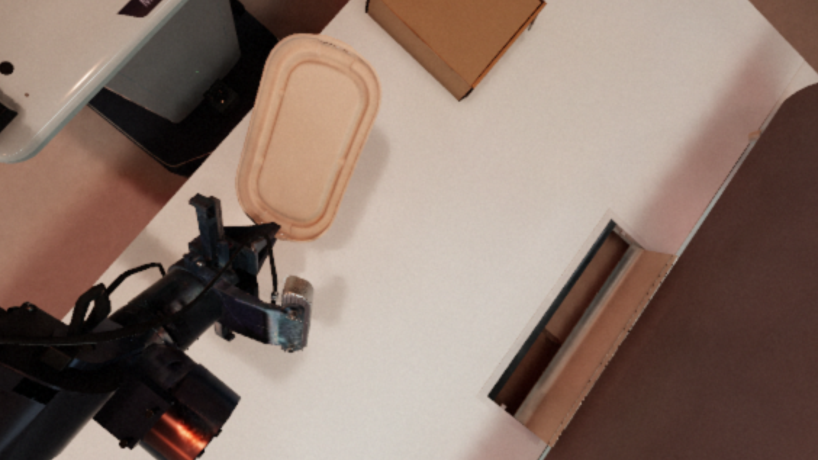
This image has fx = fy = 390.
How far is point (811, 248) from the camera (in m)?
0.50
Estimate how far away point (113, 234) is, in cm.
122.4
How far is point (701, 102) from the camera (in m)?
0.71
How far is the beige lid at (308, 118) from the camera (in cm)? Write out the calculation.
True size ≈ 19.9 cm
Endpoints: (266, 223), (341, 40)
Size in the image = √((341 − 266)² + (223 − 40)²) = 198 px
Depth = focal length × true size / size in the image = 390 × 19.9 / 198 = 39.2 cm
